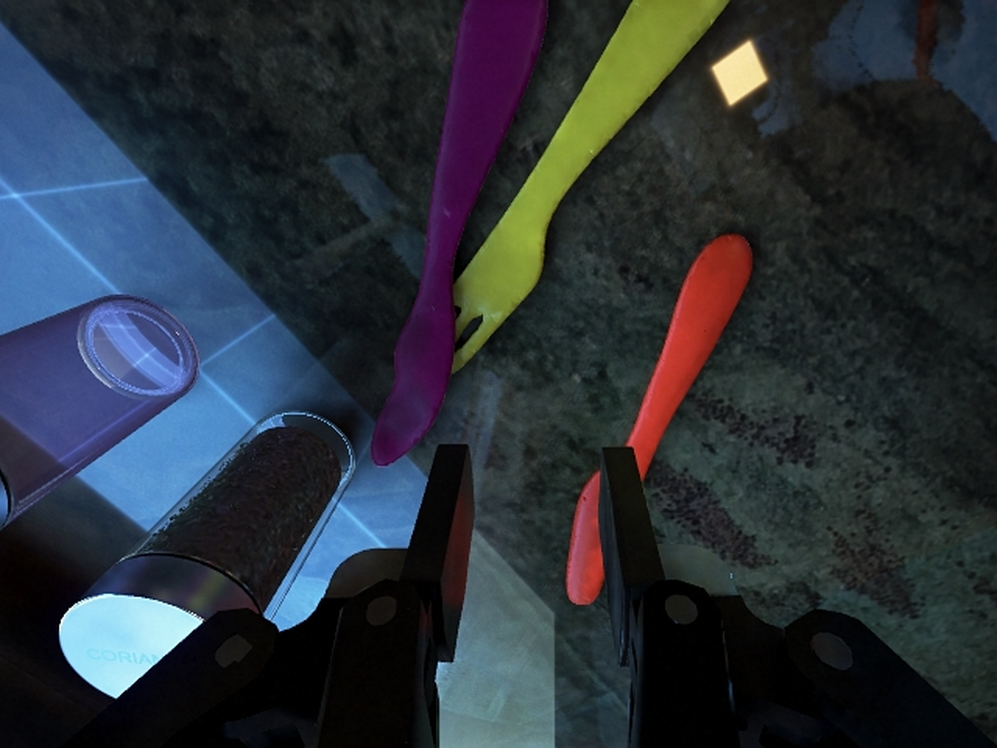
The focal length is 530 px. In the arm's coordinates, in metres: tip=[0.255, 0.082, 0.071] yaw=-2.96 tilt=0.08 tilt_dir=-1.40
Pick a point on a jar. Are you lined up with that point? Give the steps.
Jar: at (21, 398)
Going straight down, the gripper lands at: (543, 343)
Error right in the image ≈ -0.131 m
Error up in the image ≈ 0.011 m (as if seen from straight overhead; perspective puts the point's pixel below the landing spot)
Image right, in the arm's axes = (cos(yaw), sin(yaw)) = (cos(-2.96), sin(-2.96)) = (-0.984, -0.181)
Image up, in the arm's axes = (-sin(yaw), cos(yaw)) = (0.181, -0.984)
Move = error right × image right + error up × image up = -0.131 × (-0.984, -0.181) + 0.011 × (0.181, -0.984) = (0.131, 0.013) m
Goal = tip + move = (0.255, 0.082) + (0.131, 0.013) = (0.386, 0.095) m
Length of the move = √(0.131² + 0.013²) = 0.132 m
Lined up (within 0.02 m)? 0.132 ≥ 0.02, so no
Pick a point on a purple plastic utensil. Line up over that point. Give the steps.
Purple plastic utensil: at (485, 74)
Going straight down, the gripper lands at: (543, 343)
Error right in the image ≈ -0.016 m
Error up in the image ≈ 0.087 m
Image right, in the arm's axes = (cos(yaw), sin(yaw)) = (cos(-2.96), sin(-2.96)) = (-0.984, -0.181)
Image up, in the arm's axes = (-sin(yaw), cos(yaw)) = (0.181, -0.984)
Move = error right × image right + error up × image up = -0.016 × (-0.984, -0.181) + 0.087 × (0.181, -0.984) = (0.031, -0.083) m
Goal = tip + move = (0.255, 0.082) + (0.031, -0.083) = (0.286, -0.001) m
Length of the move = √(0.031² + (-0.083)²) = 0.089 m
Lined up already (within 0.02 m)? 0.089 ≥ 0.02, so no
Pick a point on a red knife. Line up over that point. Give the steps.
Red knife: at (703, 282)
Going straight down, the gripper lands at: (543, 343)
Error right in the image ≈ 0.055 m
Error up in the image ≈ 0.024 m
Image right, in the arm's axes = (cos(yaw), sin(yaw)) = (cos(-2.96), sin(-2.96)) = (-0.984, -0.181)
Image up, in the arm's axes = (-sin(yaw), cos(yaw)) = (0.181, -0.984)
Move = error right × image right + error up × image up = 0.055 × (-0.984, -0.181) + 0.024 × (0.181, -0.984) = (-0.050, -0.034) m
Goal = tip + move = (0.255, 0.082) + (-0.050, -0.034) = (0.205, 0.048) m
Length of the move = √((-0.050)² + (-0.034)²) = 0.060 m
Lined up already (within 0.02 m)? 0.060 ≥ 0.02, so no
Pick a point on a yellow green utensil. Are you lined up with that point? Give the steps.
Yellow green utensil: at (499, 270)
Going straight down, the gripper lands at: (543, 343)
Error right in the image ≈ -0.015 m
Error up in the image ≈ 0.029 m
Image right, in the arm's axes = (cos(yaw), sin(yaw)) = (cos(-2.96), sin(-2.96)) = (-0.984, -0.181)
Image up, in the arm's axes = (-sin(yaw), cos(yaw)) = (0.181, -0.984)
Move = error right × image right + error up × image up = -0.015 × (-0.984, -0.181) + 0.029 × (0.181, -0.984) = (0.020, -0.026) m
Goal = tip + move = (0.255, 0.082) + (0.020, -0.026) = (0.275, 0.056) m
Length of the move = √(0.020² + (-0.026)²) = 0.033 m
Lined up (within 0.02 m)? 0.033 ≥ 0.02, so no
